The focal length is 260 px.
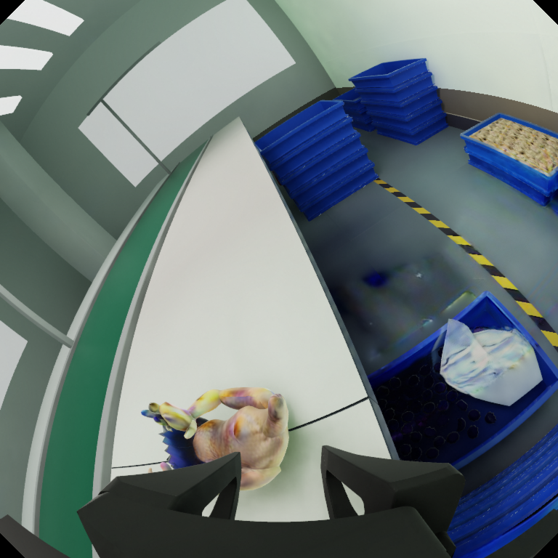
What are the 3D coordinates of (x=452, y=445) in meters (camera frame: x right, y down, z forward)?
(0.545, 0.524, 0.570)

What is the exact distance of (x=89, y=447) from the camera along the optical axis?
30.2cm

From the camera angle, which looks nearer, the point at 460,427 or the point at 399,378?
the point at 460,427

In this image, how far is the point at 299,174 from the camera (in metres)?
1.640

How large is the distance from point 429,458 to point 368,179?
68.83 inches

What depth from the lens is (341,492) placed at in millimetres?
80

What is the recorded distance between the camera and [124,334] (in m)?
0.427

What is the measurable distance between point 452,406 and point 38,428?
4.936ft

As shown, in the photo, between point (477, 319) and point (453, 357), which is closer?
point (453, 357)

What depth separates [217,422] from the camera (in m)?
0.178

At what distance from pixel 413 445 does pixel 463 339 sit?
38.3 cm

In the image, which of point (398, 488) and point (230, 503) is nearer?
point (398, 488)

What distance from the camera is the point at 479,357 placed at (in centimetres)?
62.8

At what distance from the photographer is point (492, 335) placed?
2.089 feet

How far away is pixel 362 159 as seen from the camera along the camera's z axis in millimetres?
1630

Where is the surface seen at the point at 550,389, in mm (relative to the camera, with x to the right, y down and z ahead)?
(790, 323, 405)

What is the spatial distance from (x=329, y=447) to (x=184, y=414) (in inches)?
3.86
